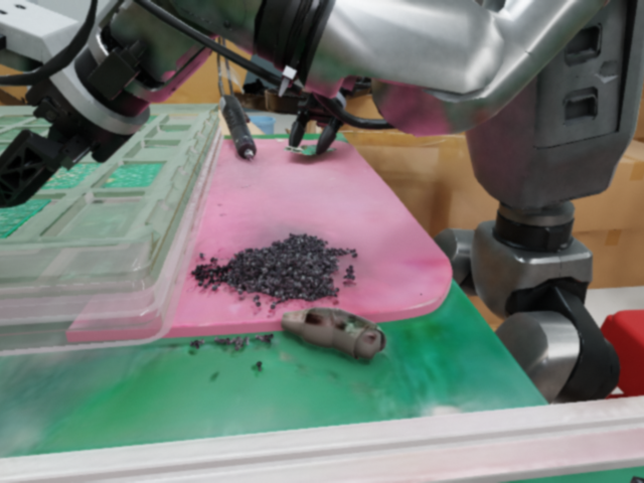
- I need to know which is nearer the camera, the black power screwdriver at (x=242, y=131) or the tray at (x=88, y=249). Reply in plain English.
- It looks like the tray is nearer.
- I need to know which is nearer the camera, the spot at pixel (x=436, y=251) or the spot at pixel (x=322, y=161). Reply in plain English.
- It looks like the spot at pixel (x=436, y=251) is nearer.
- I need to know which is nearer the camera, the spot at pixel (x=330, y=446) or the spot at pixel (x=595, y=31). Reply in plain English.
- It looks like the spot at pixel (x=330, y=446) is nearer.
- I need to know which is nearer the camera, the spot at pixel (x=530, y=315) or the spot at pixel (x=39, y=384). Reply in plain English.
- It looks like the spot at pixel (x=39, y=384) is nearer.
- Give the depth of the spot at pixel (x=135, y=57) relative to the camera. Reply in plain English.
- The depth is 10.2 inches.
